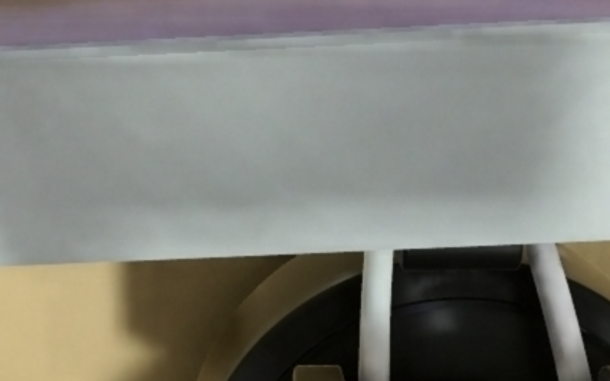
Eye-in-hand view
the depth at the spot at pixel (508, 373) in centimetres?
Answer:
The estimated depth of the spot at pixel (508, 373) from the camera is 17.0 cm.
The spot at pixel (426, 268) is how far from the camera in centimetres?
Answer:
The depth of the spot at pixel (426, 268) is 17.2 cm.
How far back from the lens is the spot at pixel (557, 141) in centimetres?
Answer:
In camera coordinates, the spot at pixel (557, 141) has a depth of 8.7 cm.
The spot at pixel (498, 340) and the spot at pixel (261, 82): distance in centimetres?
Answer:
Measured in 3D, the distance from the spot at pixel (498, 340) to the spot at pixel (261, 82) is 9.9 cm.
Of the spot at pixel (498, 340) and the spot at pixel (597, 256), which sits deeper in the scene?
Answer:
Comparing the spot at pixel (498, 340) with the spot at pixel (597, 256), the object at greater depth is the spot at pixel (597, 256).
depth of the spot at pixel (261, 82)
I need it in centimetres.
Answer:
The estimated depth of the spot at pixel (261, 82) from the camera is 8.6 cm.
Report the point-to-point distance between the spot at pixel (557, 141) and the spot at pixel (508, 373). I need it in centimetres.
Answer:
The Euclidean distance from the spot at pixel (557, 141) to the spot at pixel (508, 373) measures 9.0 cm.
